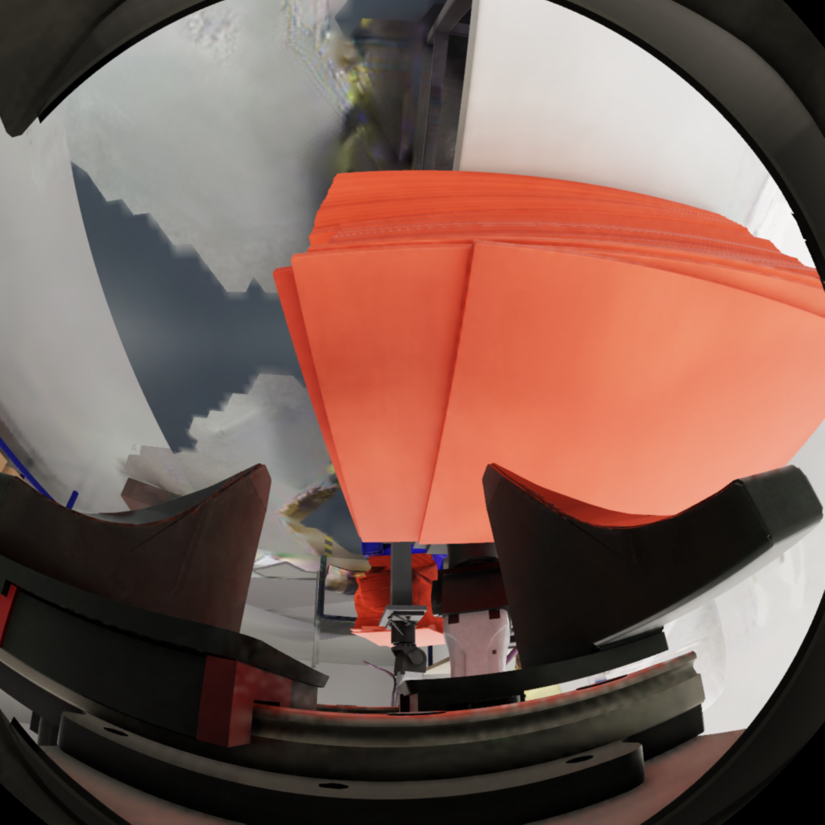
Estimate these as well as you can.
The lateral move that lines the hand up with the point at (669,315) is 5 inches to the right.
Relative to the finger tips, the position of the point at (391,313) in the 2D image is higher.
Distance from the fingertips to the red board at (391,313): 2 inches.
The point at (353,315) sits 2 inches from the gripper's fingertips.
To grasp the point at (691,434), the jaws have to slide right.
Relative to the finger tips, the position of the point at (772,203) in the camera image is higher.
